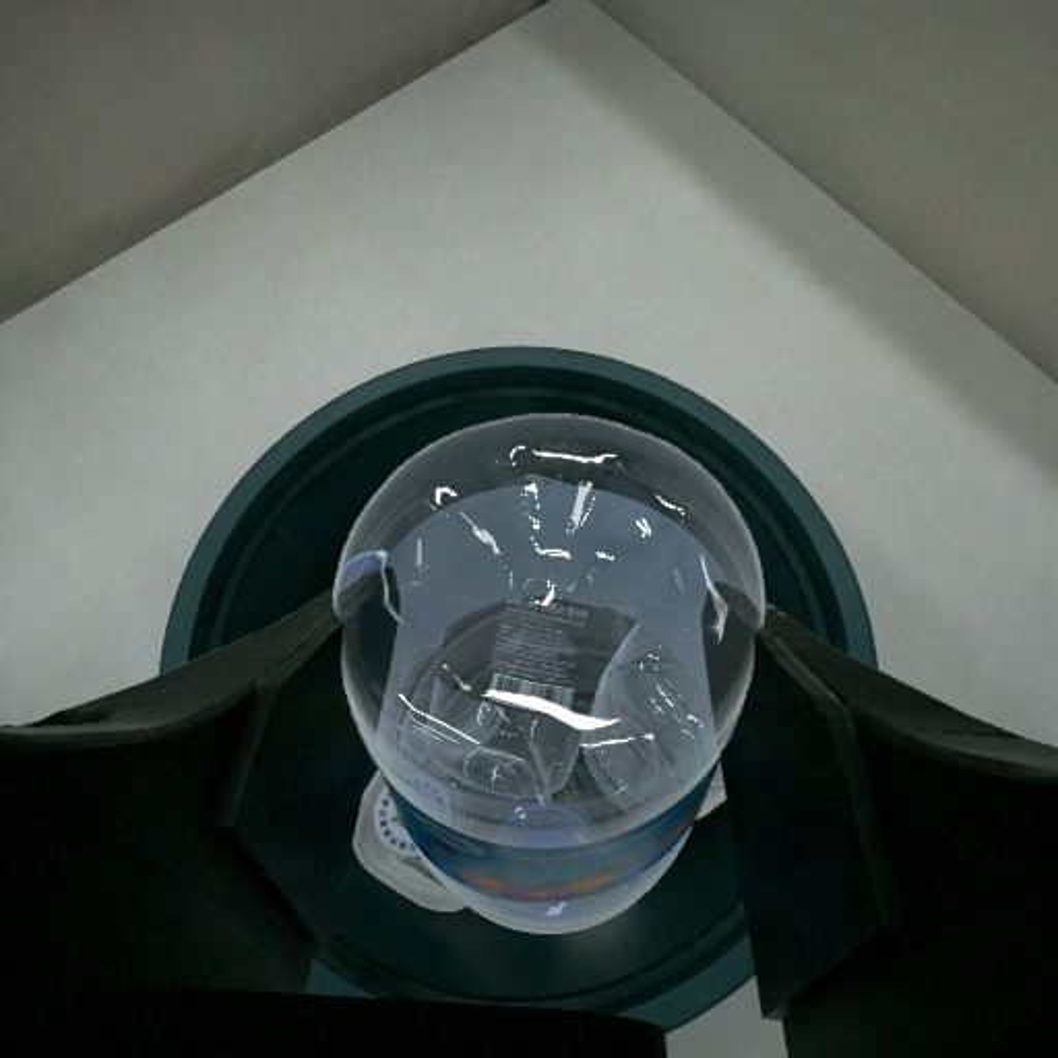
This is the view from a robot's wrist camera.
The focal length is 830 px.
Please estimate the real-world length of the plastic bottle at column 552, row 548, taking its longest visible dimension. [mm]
86 millimeters

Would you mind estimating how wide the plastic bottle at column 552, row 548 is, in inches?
2.4 inches

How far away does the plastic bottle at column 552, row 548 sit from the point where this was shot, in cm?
13.0 centimeters

